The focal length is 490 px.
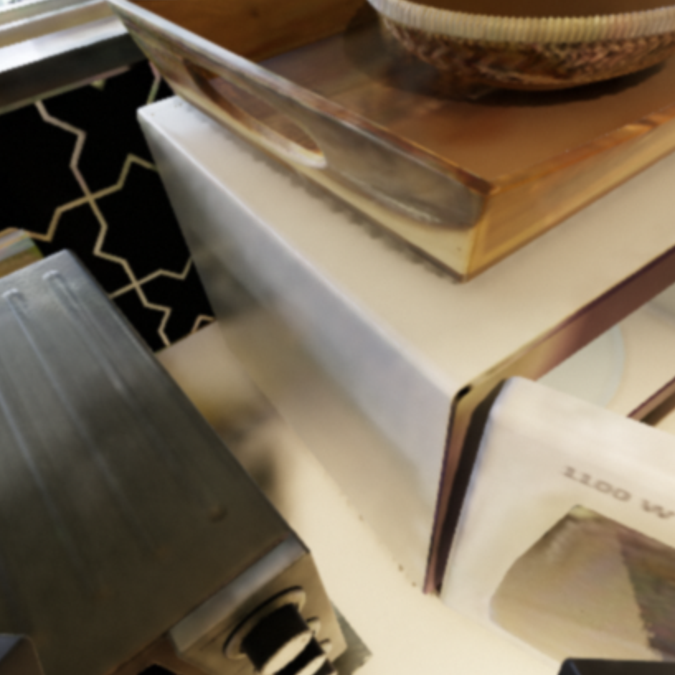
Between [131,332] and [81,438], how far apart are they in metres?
0.08

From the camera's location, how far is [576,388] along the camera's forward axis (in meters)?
0.48

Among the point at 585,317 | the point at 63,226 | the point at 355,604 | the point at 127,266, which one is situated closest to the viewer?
the point at 585,317

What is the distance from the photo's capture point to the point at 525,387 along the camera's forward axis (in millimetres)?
198

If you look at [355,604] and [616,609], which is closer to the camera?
[616,609]

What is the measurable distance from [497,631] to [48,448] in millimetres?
334

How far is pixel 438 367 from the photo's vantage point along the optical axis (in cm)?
21.0

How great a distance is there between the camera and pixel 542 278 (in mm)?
243

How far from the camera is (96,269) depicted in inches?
21.93

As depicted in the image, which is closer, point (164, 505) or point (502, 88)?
point (164, 505)

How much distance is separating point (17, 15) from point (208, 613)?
578 millimetres

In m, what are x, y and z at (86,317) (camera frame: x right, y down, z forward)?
(-0.163, -0.010, 0.331)

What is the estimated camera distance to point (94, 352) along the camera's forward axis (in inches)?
12.15

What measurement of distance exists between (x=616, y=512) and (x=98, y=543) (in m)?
0.22

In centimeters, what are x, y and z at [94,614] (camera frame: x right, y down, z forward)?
(-10.2, 11.8, 19.9)

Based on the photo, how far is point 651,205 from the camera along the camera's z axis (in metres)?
0.28

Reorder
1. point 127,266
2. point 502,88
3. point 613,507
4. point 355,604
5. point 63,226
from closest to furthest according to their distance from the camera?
point 613,507, point 502,88, point 355,604, point 63,226, point 127,266

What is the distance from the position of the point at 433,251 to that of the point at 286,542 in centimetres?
15.1

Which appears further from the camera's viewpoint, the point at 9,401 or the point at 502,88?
the point at 502,88

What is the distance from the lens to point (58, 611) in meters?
0.20

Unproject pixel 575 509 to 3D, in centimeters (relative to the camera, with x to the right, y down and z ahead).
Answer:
(9.9, 7.2, 19.6)

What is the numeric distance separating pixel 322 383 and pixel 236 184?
14.2cm

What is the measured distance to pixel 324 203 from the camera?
0.31 m
